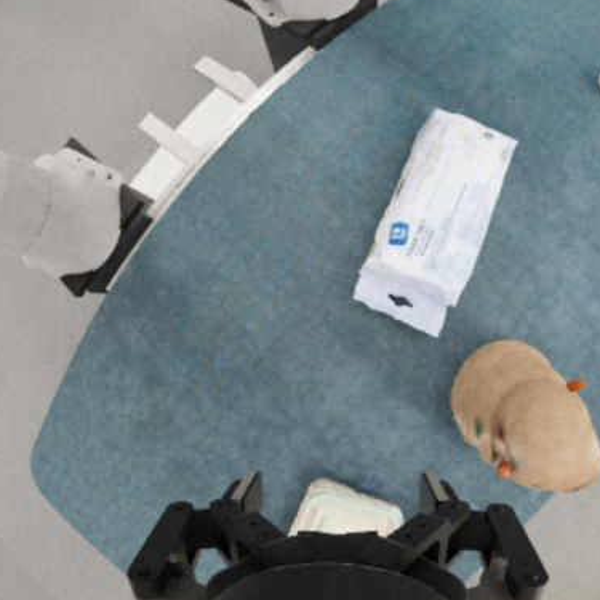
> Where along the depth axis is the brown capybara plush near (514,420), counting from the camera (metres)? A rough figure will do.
0.26
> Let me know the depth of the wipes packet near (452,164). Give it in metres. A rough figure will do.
0.37
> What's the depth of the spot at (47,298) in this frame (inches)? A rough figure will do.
54
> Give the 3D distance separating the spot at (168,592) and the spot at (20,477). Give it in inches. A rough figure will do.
78
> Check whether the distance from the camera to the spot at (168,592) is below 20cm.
yes
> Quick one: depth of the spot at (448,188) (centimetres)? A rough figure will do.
37
